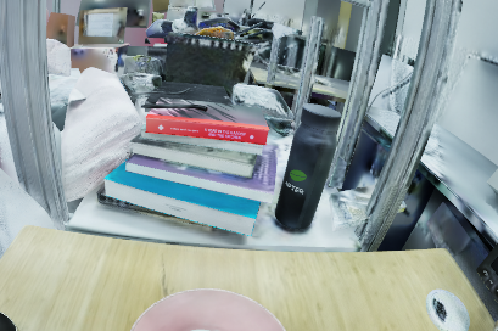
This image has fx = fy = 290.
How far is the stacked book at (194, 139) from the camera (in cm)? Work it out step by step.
Actual span ≈ 23.4 cm
Endpoints: (141, 130), (261, 152)
Span in the image = √((261 − 141)² + (152 − 130)²) = 122 px
Distance from the camera = focal length × actual span / span in the image = 290 × 23.4 / 122 = 55.6 cm
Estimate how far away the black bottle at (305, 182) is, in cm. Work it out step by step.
Actual span ≈ 7.5 cm
Endpoints: (283, 176), (323, 188)
Span in the image = √((323 − 283)² + (188 − 176)²) = 42 px
Distance from the camera = focal length × actual span / span in the image = 290 × 7.5 / 42 = 51.8 cm
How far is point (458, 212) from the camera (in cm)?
75.9
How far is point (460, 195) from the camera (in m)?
0.698
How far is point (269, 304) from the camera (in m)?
0.320
